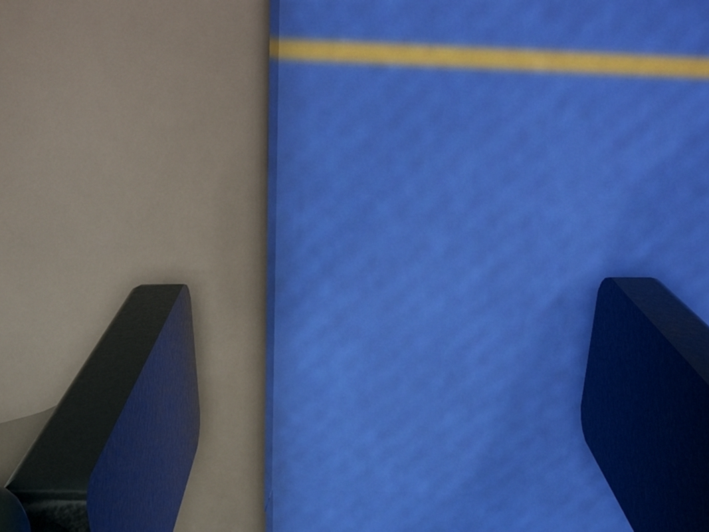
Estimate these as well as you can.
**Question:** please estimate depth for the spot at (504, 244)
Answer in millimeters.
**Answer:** Looks like 93 millimeters.

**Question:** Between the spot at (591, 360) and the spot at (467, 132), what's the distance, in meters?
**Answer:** Best guess: 0.031 meters.

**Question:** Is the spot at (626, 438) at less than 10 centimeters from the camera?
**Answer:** yes

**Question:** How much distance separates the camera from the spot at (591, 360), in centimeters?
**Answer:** Estimated at 8.8 centimeters.

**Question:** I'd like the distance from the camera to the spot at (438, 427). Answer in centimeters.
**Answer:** The depth is 10.2 centimeters.

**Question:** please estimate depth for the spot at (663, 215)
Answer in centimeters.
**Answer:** Somewhere near 9.2 centimeters.

